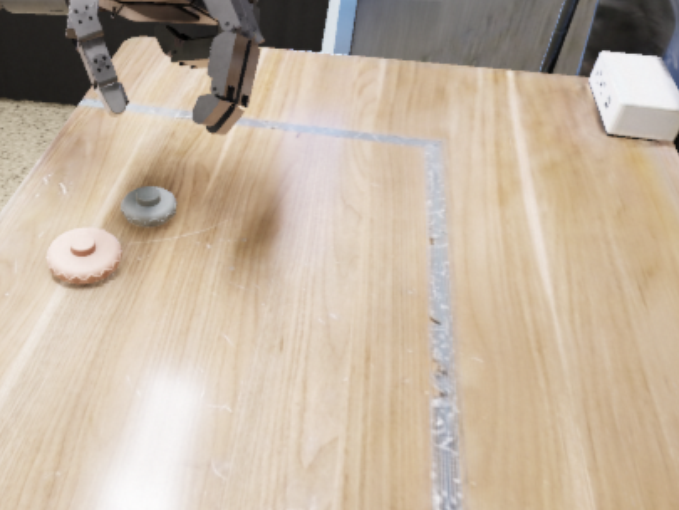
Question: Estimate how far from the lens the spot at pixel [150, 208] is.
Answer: 732 millimetres

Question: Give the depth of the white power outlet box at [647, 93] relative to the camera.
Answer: 960 millimetres

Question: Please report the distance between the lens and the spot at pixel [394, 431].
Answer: 596 millimetres

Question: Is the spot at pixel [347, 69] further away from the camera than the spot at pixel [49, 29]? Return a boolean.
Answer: false

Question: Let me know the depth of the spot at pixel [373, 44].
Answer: 2330 millimetres

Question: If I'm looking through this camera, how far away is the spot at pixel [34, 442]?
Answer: 528 millimetres

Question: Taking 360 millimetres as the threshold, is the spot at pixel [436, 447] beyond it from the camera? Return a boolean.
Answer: true

